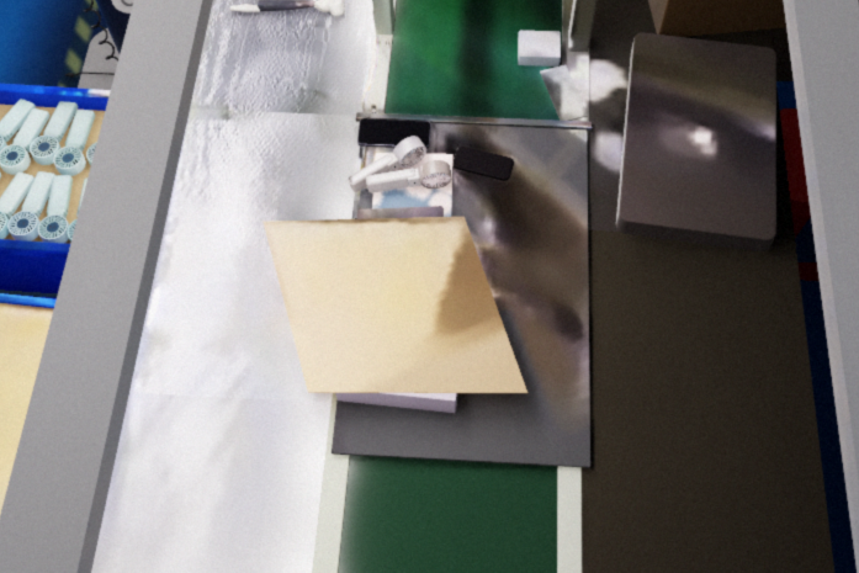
Ignore everything else; how wide is the tan sheet at pixel (391, 312)?
(A) 0.40 m
(B) 0.63 m
(A) 0.40 m
dist the dark grey board at pixel (518, 233) to the tan sheet at pixel (391, 312)?
(A) 0.33 m
(B) 0.16 m
(A) 0.33 m
